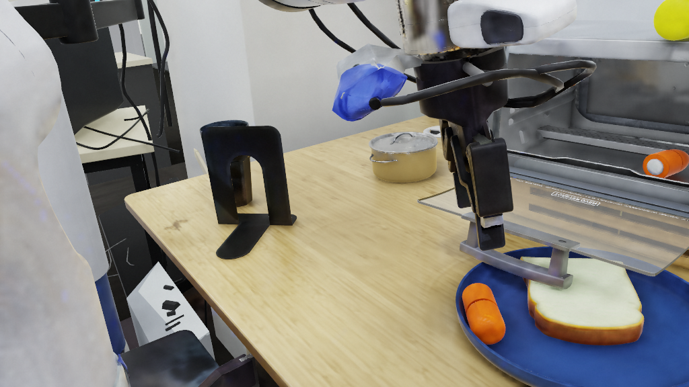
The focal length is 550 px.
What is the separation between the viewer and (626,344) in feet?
1.67

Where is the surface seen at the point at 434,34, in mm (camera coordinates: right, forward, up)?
(67, 406, 118)

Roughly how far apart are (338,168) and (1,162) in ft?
2.66

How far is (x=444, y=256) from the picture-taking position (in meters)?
0.69

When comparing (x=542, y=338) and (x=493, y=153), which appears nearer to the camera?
(x=493, y=153)

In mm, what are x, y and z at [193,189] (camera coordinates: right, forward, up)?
(-274, 990, 8)

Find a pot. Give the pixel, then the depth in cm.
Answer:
[425,168], 93.2 cm

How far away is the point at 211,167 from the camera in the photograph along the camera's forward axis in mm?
796

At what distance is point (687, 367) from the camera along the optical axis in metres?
0.48

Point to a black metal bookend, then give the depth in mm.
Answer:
(265,138), 759 mm

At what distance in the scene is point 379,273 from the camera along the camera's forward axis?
2.191 ft

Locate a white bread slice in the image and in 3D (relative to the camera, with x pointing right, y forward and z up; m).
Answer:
(576, 315), at (0.221, 0.521, -0.116)

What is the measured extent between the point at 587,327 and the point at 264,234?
45.2 centimetres

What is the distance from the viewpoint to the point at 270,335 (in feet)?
1.86

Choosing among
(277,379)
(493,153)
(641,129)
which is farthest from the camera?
(641,129)

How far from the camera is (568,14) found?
1.268 ft

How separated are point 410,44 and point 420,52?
13mm

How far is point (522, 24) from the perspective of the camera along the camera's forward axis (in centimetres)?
36.9

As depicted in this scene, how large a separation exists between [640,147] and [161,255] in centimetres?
148.1

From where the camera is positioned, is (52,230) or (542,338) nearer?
(52,230)
